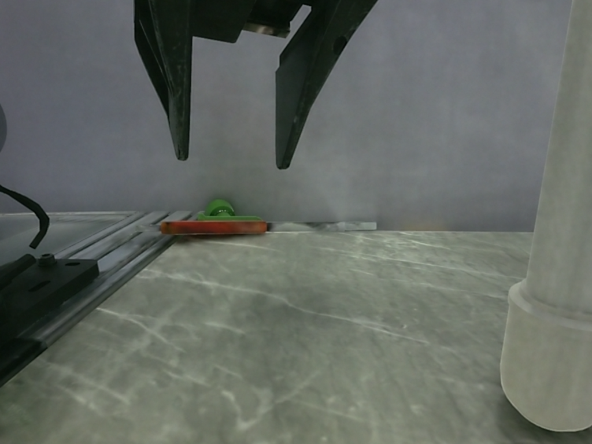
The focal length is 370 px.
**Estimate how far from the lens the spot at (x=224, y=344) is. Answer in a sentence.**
The distance between the lens and the spot at (x=224, y=344) is 198 millimetres.

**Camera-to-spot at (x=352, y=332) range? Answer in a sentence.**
From where the picture was taken, the spot at (x=352, y=332) is about 205 millimetres away.

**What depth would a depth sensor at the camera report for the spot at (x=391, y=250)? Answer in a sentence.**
The z-distance from the camera to the spot at (x=391, y=250) is 324 millimetres.

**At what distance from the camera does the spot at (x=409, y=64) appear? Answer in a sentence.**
The spot at (x=409, y=64) sits 402 millimetres from the camera.

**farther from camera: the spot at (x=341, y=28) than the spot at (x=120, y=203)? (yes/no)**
no

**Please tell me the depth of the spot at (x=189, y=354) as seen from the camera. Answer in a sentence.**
The camera is separated from the spot at (x=189, y=354) by 191 millimetres.

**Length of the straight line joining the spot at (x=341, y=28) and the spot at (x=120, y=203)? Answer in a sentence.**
The 3D distance between the spot at (x=341, y=28) and the spot at (x=120, y=203) comes to 392 millimetres.

